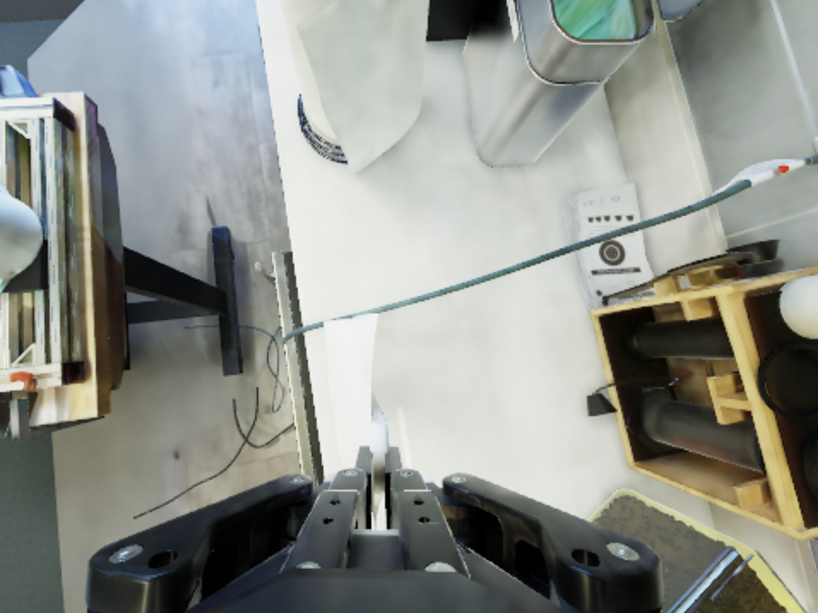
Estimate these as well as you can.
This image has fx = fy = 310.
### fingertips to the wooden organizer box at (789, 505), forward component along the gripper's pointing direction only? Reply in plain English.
Along the tool axis, the wooden organizer box at (789, 505) sits beyond the tool tip by 15.6 cm.

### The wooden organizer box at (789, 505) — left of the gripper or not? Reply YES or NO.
NO

